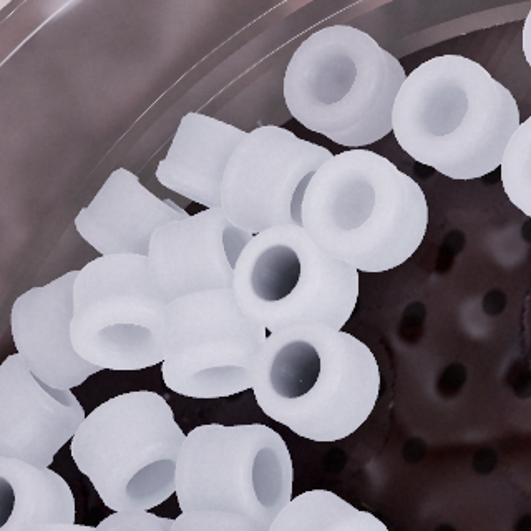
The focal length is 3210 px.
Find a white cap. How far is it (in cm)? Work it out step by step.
Position in the image: (332, 370)
Edges: (256, 356), (373, 404)
Span in pixels = sqrt((373 - 256)^2 + (404 - 356)^2) = 126 px
True span: about 2.7 cm
Depth = focal length * true span / span in pixels = 3210 * 2.7 / 126 = 68.8 cm
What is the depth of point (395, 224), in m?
0.68
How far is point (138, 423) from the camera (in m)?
0.69
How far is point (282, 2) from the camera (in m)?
0.70
